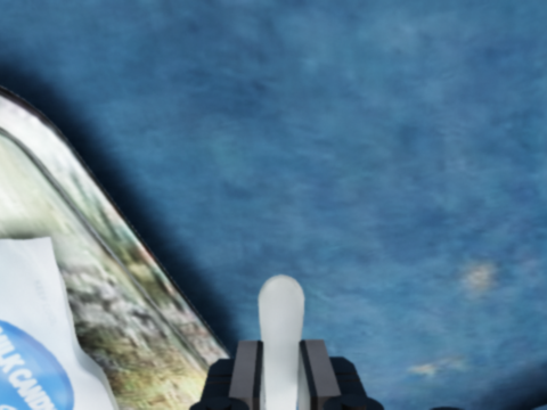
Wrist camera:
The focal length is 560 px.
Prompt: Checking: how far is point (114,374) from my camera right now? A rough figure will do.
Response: Approximately 11 in.

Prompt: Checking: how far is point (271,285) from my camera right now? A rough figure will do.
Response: Approximately 6 in.

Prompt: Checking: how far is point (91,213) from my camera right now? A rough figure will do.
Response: Approximately 7 in.

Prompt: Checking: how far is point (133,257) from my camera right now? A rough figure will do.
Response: Approximately 8 in.

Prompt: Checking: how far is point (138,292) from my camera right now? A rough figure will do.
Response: Approximately 9 in.

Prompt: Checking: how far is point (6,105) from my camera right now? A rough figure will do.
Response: Approximately 6 in.

